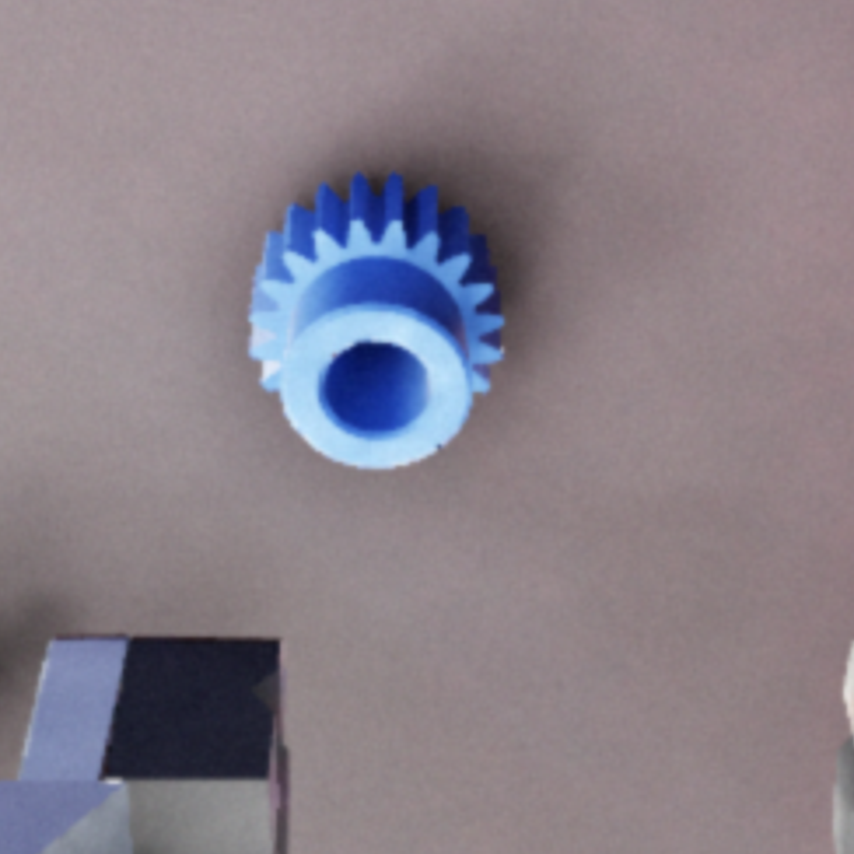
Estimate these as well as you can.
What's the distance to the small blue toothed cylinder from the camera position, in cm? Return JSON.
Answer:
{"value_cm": 20.5}
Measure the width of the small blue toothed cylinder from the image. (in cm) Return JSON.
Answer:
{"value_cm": 2.2}
